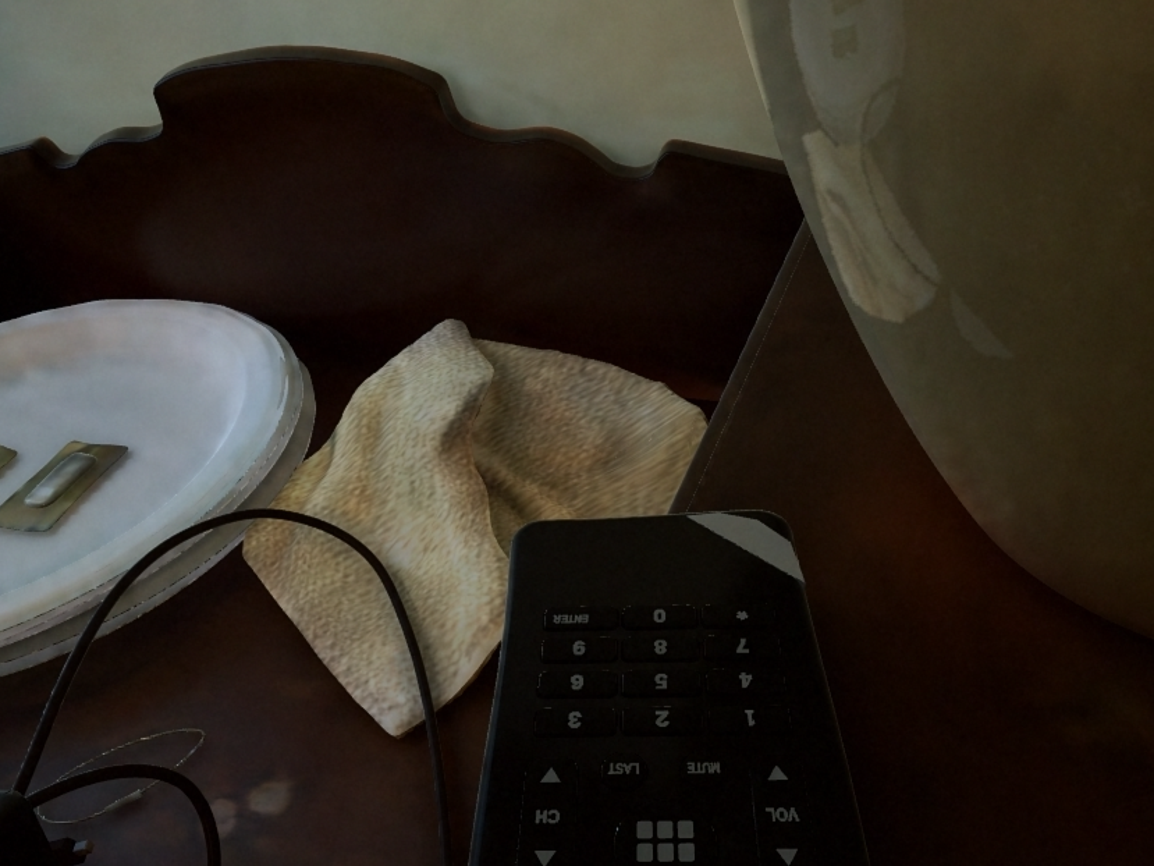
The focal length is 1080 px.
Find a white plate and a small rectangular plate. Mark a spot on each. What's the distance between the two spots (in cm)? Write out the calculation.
White plate: at (2, 390), depth: about 55.7 cm
Small rectangular plate: at (22, 506), depth: about 46.7 cm
Gap in the image plane: about 8.2 cm
Depth gap = 55.7 - 46.7 = 9.0 cm
Straight-line distance = sqrt(gap in the image plane^2 + depth gap^2) = sqrt(8.2^2 + 9.0^2) = 12.2 cm
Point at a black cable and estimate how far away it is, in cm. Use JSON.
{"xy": [281, 514], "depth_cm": 39.3}
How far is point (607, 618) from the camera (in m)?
0.19
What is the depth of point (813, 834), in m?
0.15
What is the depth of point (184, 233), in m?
0.56
